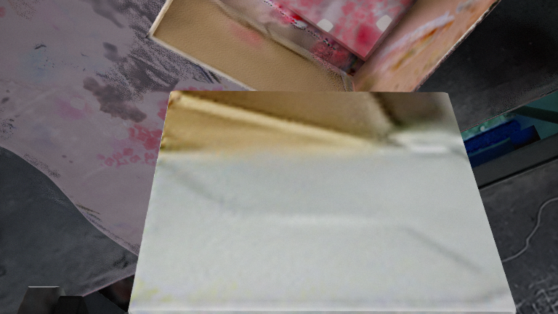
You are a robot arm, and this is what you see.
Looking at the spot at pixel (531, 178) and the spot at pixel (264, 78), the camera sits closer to the spot at pixel (264, 78).
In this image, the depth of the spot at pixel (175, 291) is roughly 110 mm.
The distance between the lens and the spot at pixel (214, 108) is 146 mm.
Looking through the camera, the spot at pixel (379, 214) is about 124 mm away.
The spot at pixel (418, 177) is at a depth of 131 mm.
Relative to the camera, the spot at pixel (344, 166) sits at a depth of 133 mm.
